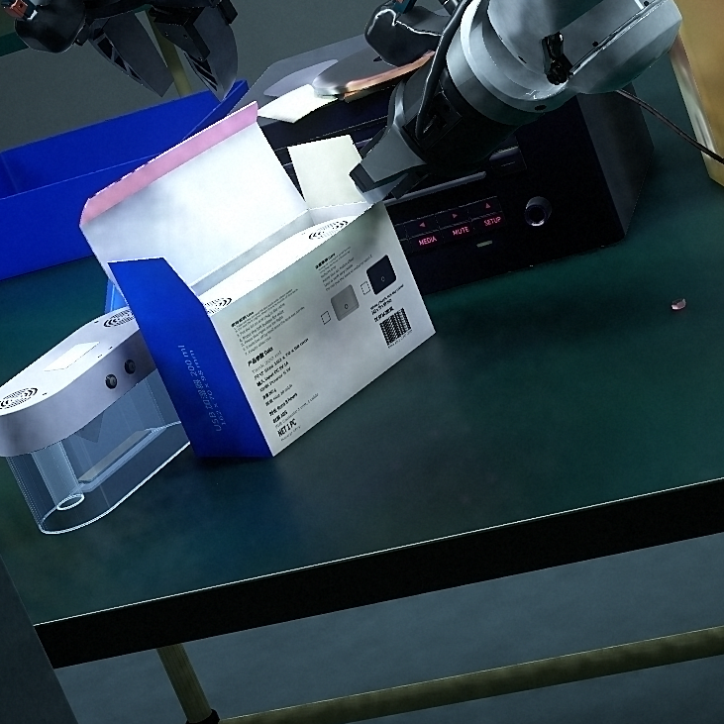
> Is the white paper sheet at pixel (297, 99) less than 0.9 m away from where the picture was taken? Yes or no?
No.
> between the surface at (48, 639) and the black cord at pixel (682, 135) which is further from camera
The black cord at pixel (682, 135).
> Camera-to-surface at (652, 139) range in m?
1.85 m.
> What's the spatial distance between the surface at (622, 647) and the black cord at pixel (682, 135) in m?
0.90 m.
